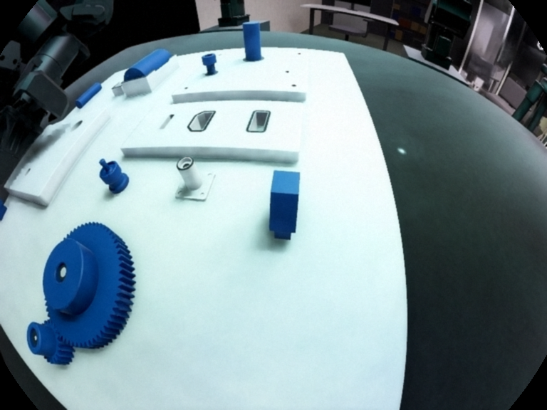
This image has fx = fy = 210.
Q: For this image, determine the depth of the large blue gear at [75, 317]. (in metres) Roughly is fine. Digits only.
A: 0.06
Q: What's the camera's distance to point [417, 65] (metres)? Roughly is fine. Digits only.
A: 0.25
Q: how far apart the thin blue rod at [98, 87] and the small blue stepped cylinder at [118, 181]
(in metres) Roughly is fine. Digits only.
A: 0.26
Q: Is the gap between the camera and point [462, 208] smaller than 0.04 m? Yes or no?
A: no
Q: the small blue stepped cylinder at [118, 181] further from lens than the small blue block at [283, 184]
Yes or no?
A: yes
Q: Estimate the camera's range to point [186, 217]. (in metres) Roughly is fine. Digits only.
A: 0.09
Q: Less than 0.12 m between the lens and the small blue bolt at [207, 60]? Yes or no?
A: no
